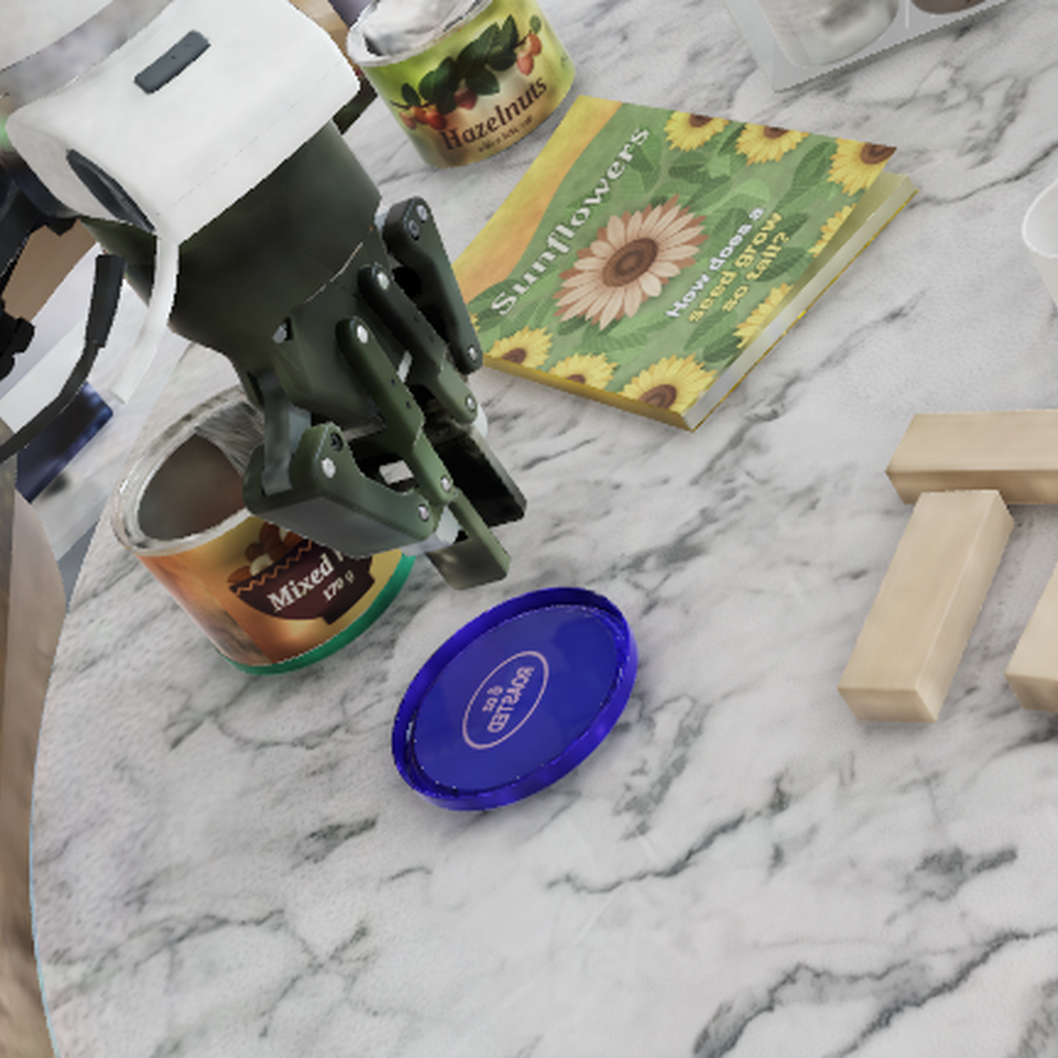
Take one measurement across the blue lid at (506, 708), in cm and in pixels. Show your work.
True size ≈ 8.7 cm
Opposite edges: (420, 795), (613, 602)
Size in pixels = √((613 - 420)² + (795 - 602)²) = 273 px
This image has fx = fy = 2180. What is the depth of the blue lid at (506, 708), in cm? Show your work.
Depth = focal length · true size / size in pixels = 2180 · 8.7 / 273 = 69.5 cm
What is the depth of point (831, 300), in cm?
76.7
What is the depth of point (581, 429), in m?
0.787
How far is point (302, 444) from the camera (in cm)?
61.4
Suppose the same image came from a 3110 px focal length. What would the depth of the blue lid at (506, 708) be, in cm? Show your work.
Depth = focal length · true size / size in pixels = 3110 · 8.7 / 273 = 99.1 cm
